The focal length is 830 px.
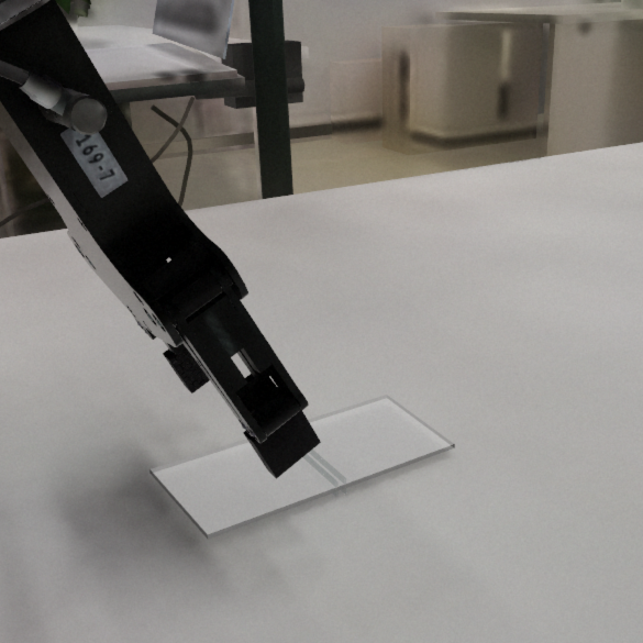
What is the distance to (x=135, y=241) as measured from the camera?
23.0 centimetres

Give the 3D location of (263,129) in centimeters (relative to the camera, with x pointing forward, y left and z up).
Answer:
(84.1, 5.9, 19.5)

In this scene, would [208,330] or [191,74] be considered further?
[191,74]

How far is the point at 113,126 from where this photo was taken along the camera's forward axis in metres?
0.220

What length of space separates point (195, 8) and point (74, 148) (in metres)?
0.630

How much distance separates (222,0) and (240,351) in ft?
1.796

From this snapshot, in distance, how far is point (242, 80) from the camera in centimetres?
73.4

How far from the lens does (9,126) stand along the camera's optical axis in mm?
224

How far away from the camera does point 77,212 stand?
0.222 m

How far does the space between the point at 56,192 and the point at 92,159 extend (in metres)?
0.018

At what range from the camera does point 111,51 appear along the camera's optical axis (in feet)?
3.311

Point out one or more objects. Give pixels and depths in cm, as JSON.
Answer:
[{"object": "screen stand", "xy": [272, 80], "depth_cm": 82.1}, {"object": "long clear divider", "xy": [215, 485], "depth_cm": 30.1}]

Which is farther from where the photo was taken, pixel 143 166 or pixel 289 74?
pixel 289 74

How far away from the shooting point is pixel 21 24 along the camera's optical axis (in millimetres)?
201

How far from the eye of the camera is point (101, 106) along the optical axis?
188mm

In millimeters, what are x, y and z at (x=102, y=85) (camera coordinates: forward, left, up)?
(215, 57, 61)

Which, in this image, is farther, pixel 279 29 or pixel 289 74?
pixel 289 74

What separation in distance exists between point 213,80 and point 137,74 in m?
0.069
